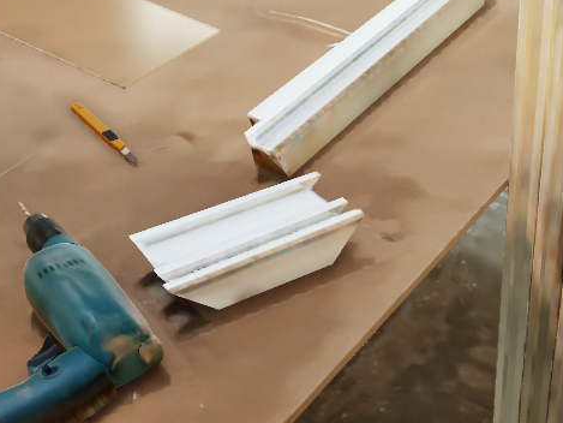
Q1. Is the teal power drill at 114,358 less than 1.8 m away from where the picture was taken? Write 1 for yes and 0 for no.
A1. 1

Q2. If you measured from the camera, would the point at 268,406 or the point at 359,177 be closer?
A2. The point at 268,406

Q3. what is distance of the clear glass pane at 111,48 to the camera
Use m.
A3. 1.51 m

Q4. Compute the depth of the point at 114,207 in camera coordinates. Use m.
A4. 1.23 m

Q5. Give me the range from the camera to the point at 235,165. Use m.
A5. 1.31 m

